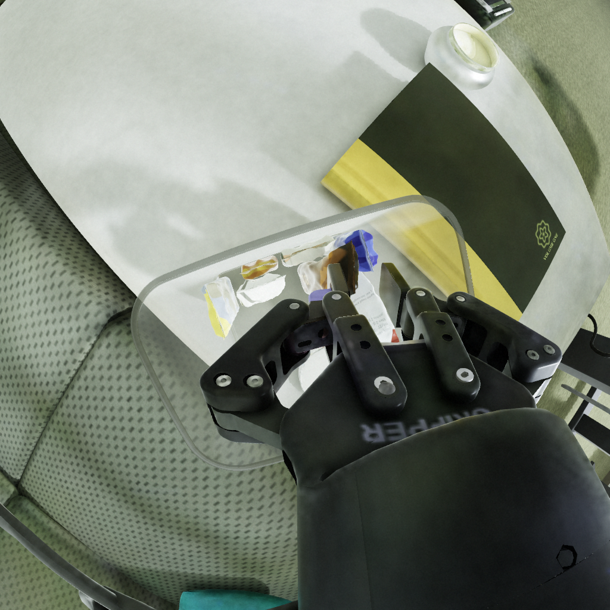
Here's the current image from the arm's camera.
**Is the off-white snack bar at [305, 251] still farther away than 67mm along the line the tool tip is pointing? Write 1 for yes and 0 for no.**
0

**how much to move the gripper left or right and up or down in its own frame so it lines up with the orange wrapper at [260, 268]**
left 66mm / down 22mm

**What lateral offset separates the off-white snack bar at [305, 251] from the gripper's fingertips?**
left 31mm

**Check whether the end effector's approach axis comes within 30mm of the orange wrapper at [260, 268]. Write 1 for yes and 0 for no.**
0

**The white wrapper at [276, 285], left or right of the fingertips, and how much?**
left 49mm

